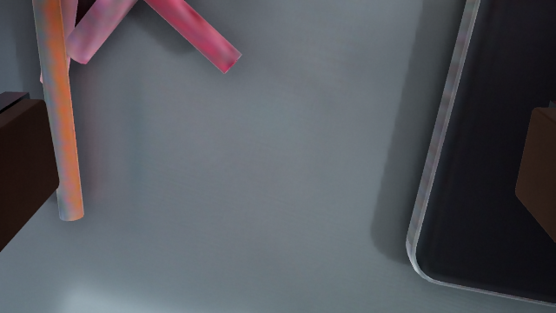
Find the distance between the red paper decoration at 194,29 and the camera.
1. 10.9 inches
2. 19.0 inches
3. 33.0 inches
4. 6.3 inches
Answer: 4
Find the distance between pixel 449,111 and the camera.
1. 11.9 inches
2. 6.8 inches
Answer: 2
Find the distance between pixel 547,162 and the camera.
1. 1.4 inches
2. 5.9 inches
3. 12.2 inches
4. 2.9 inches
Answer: 4
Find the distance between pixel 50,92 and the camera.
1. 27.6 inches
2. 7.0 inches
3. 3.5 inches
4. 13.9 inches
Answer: 2
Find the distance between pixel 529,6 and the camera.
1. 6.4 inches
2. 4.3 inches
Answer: 1
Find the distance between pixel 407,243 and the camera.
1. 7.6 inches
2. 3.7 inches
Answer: 1
